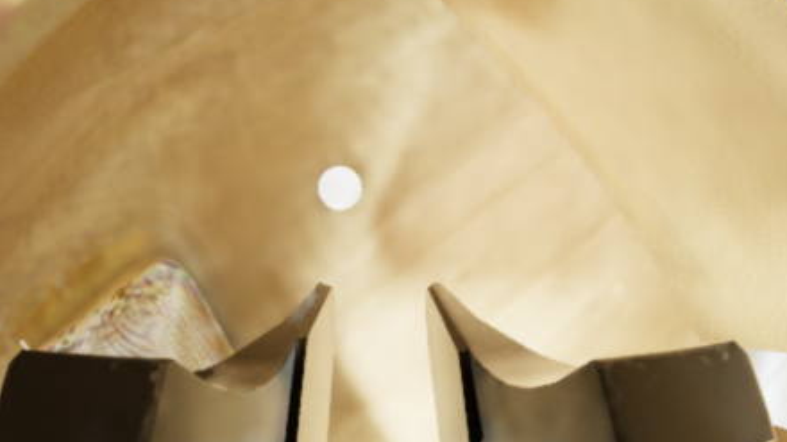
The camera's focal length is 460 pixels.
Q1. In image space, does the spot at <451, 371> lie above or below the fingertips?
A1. Below

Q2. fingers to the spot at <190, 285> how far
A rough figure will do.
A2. 8 cm

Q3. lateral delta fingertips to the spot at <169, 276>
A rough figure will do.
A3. Left: 8 cm

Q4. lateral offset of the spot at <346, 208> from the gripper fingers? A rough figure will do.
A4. Left: 1 cm

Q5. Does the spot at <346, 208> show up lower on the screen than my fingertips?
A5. No

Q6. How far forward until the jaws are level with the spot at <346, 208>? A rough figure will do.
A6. 4 cm

